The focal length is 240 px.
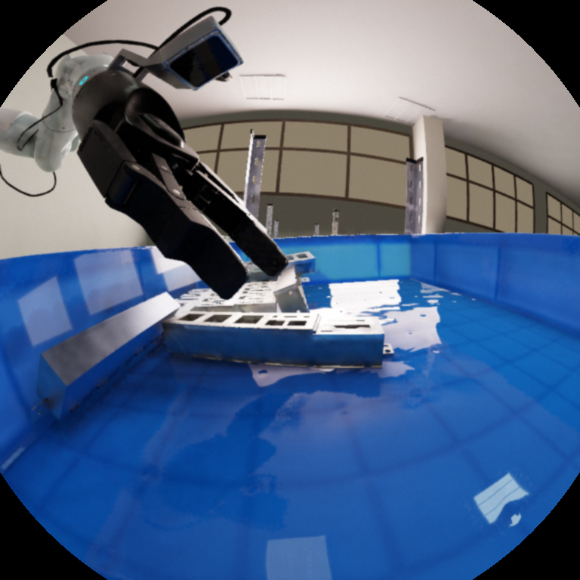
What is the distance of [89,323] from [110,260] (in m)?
0.046

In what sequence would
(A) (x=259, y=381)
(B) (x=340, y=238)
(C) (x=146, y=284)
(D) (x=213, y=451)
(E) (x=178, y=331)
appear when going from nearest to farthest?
(D) (x=213, y=451) < (A) (x=259, y=381) < (E) (x=178, y=331) < (C) (x=146, y=284) < (B) (x=340, y=238)

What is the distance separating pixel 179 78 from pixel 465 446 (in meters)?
0.251

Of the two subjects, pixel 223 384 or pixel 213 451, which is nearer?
pixel 213 451

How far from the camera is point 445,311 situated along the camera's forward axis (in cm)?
17.7

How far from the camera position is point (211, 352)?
0.414 ft

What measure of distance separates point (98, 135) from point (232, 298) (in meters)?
0.166

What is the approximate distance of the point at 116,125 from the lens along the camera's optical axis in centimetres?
9.0

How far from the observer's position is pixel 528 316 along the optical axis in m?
0.131

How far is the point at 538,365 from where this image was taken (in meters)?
0.070

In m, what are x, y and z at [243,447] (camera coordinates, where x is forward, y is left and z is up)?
(0.063, 0.015, -0.050)

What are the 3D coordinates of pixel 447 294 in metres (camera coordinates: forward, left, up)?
(0.235, -0.185, -0.006)

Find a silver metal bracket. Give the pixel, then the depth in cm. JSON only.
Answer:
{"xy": [118, 341], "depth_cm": 8.6}

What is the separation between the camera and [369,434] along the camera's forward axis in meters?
0.064

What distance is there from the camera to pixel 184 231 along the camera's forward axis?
0.268 ft

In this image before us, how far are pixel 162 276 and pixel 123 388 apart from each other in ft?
0.422

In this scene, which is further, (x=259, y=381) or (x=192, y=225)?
(x=259, y=381)

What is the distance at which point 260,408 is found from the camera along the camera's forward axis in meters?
0.083
